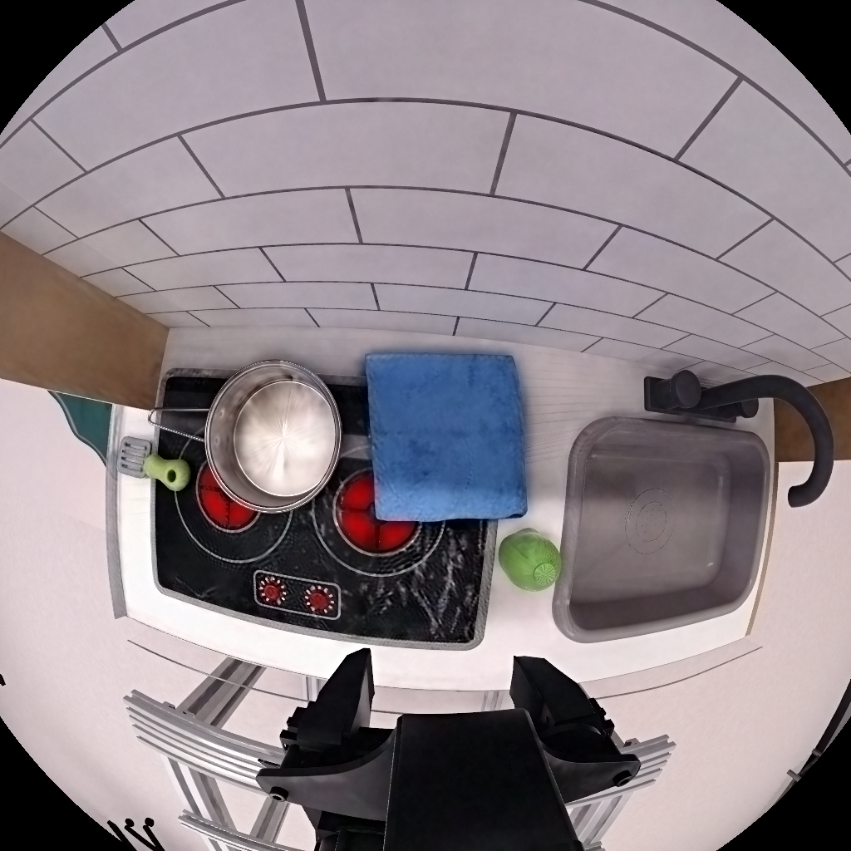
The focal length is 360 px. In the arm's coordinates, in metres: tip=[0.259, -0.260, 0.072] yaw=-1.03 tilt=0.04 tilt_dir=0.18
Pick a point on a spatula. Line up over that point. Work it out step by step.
Spatula: at (166, 472)
Going straight down, the gripper lands at: (434, 582)
Error right in the image ≈ -0.202 m
Error up in the image ≈ 0.072 m
Image right, in the arm's axes = (cos(yaw), sin(yaw)) = (cos(-1.03), sin(-1.03)) = (0.515, -0.857)
Image up, in the arm's axes = (-sin(yaw), cos(yaw)) = (0.857, 0.515)
Move = error right × image right + error up × image up = -0.202 × (0.515, -0.857) + 0.072 × (0.857, 0.515) = (-0.042, 0.210) m
Goal = tip + move = (0.259, -0.260) + (-0.042, 0.210) = (0.217, -0.050) m
Distance to move = √((-0.042)² + 0.210²) = 0.214 m
Lined up already (within 0.02 m)? 0.214 ≥ 0.02, so no
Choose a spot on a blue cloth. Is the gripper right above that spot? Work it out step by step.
Blue cloth: at (455, 403)
Going straight down, the gripper lands at: (434, 582)
Error right in the image ≈ 0.014 m
Error up in the image ≈ 0.122 m
Image right, in the arm's axes = (cos(yaw), sin(yaw)) = (cos(-1.03), sin(-1.03)) = (0.515, -0.857)
Image up, in the arm's axes = (-sin(yaw), cos(yaw)) = (0.857, 0.515)
Move = error right × image right + error up × image up = 0.014 × (0.515, -0.857) + 0.122 × (0.857, 0.515) = (0.112, 0.051) m
Goal = tip + move = (0.259, -0.260) + (0.112, 0.051) = (0.371, -0.209) m
Distance to move = √(0.112² + 0.051²) = 0.123 m
Lined up (within 0.02 m)? 0.123 ≥ 0.02, so no
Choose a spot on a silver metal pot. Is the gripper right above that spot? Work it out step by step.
Silver metal pot: at (267, 443)
Going straight down, the gripper lands at: (434, 582)
Error right in the image ≈ -0.117 m
Error up in the image ≈ 0.096 m
Image right, in the arm's axes = (cos(yaw), sin(yaw)) = (cos(-1.03), sin(-1.03)) = (0.515, -0.857)
Image up, in the arm's axes = (-sin(yaw), cos(yaw)) = (0.857, 0.515)
Move = error right × image right + error up × image up = -0.117 × (0.515, -0.857) + 0.096 × (0.857, 0.515) = (0.022, 0.150) m
Goal = tip + move = (0.259, -0.260) + (0.022, 0.150) = (0.281, -0.110) m
Distance to move = √(0.022² + 0.150²) = 0.152 m
Lined up (within 0.02 m)? 0.152 ≥ 0.02, so no
